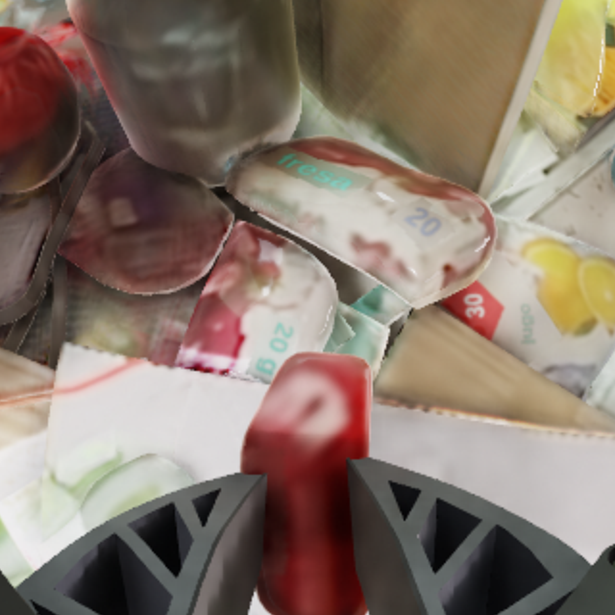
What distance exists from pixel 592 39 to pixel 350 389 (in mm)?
224

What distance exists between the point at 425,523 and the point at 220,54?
0.559 ft

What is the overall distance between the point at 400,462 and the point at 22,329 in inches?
6.37

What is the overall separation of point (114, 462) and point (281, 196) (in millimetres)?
110

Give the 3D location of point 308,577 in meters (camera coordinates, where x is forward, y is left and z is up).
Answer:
(0.111, 0.000, -0.047)

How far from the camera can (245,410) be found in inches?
8.46

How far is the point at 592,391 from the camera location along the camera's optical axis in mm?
231

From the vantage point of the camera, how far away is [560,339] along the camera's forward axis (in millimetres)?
235

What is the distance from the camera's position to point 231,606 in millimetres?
89

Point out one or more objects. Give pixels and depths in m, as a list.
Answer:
- glossy red block [289, 427]: 0.117 m
- candy packet [404, 208]: 0.220 m

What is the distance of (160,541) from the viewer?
9.6cm

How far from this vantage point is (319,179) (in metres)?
0.239

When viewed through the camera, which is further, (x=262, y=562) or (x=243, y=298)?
(x=243, y=298)

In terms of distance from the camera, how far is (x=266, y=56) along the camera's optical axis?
0.226m

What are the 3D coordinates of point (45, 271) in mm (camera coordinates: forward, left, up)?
(266, 109, 13)

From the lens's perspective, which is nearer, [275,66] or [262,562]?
[262,562]

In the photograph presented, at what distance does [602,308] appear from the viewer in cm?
24.2
